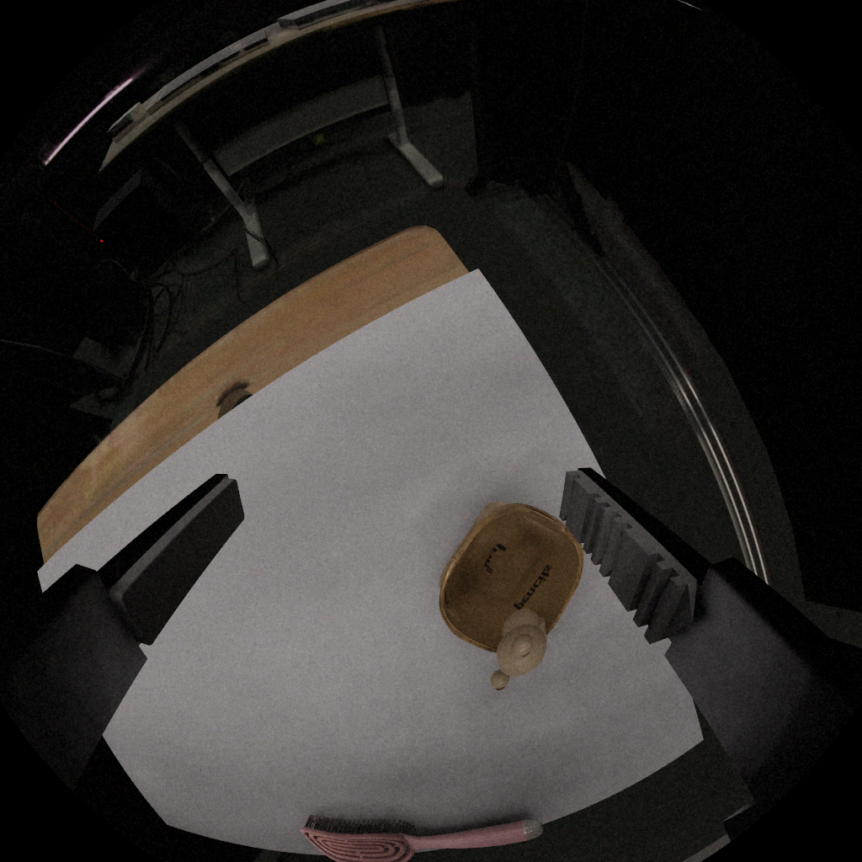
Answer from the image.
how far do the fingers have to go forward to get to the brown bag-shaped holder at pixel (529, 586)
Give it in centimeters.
9.3
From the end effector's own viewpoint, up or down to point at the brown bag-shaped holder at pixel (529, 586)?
down
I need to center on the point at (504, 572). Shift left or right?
right
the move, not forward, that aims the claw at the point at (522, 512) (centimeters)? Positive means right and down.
(5.4, 4.6)
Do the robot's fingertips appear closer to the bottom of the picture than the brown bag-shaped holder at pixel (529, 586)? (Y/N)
N
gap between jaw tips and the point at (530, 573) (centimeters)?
17.2
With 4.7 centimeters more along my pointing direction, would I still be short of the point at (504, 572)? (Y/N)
Y
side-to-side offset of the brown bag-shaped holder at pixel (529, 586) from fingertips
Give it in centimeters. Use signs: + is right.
7.4
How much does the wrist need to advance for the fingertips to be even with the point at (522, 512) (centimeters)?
7.2
